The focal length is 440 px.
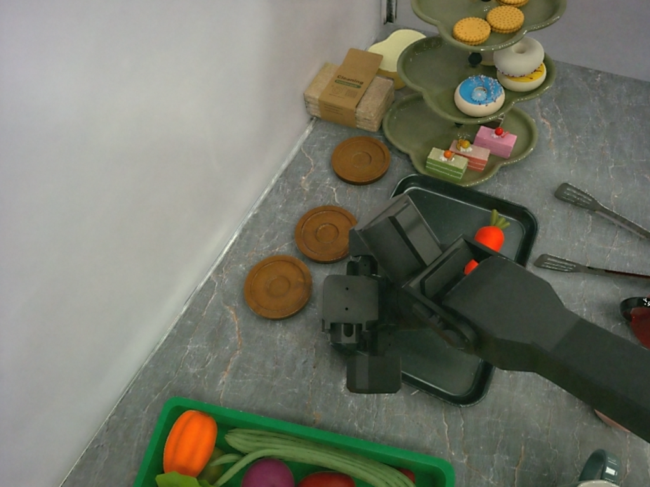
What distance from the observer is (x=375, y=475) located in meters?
0.509

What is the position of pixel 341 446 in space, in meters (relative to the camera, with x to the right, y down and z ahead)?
(0.020, 0.249, 0.535)

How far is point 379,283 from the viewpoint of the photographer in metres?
0.445

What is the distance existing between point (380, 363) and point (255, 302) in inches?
10.96

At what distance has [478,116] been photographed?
657mm

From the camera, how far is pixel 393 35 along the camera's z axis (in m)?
0.918

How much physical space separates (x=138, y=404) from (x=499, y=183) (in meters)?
0.683

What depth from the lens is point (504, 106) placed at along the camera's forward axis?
659 millimetres

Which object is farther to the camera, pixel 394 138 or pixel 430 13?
pixel 394 138

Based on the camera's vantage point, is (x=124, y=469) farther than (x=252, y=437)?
Yes

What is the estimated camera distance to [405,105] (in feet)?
2.848

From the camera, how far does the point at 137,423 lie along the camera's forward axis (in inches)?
24.36

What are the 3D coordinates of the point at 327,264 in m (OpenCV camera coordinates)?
(0.004, 0.035, 0.717)

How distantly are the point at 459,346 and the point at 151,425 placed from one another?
483 mm

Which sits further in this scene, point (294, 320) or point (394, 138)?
point (394, 138)

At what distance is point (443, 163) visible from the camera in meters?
0.754

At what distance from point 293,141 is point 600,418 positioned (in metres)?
0.680
